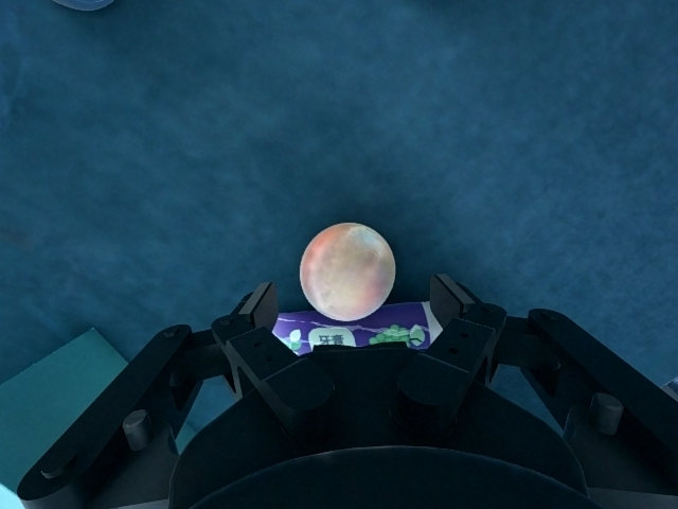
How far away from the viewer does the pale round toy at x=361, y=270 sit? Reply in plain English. Around 0.147 m.
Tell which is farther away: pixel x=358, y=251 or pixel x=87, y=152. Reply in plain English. Pixel x=87, y=152, by depth.
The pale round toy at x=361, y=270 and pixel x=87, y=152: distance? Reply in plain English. The distance is about 0.208 m.
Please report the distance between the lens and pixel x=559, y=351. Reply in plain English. Its depth is about 0.081 m.
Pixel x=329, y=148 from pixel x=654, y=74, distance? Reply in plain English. I'd say 0.212 m.
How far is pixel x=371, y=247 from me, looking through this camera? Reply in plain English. 0.150 m.
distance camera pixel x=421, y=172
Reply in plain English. Somewhere near 0.190 m.
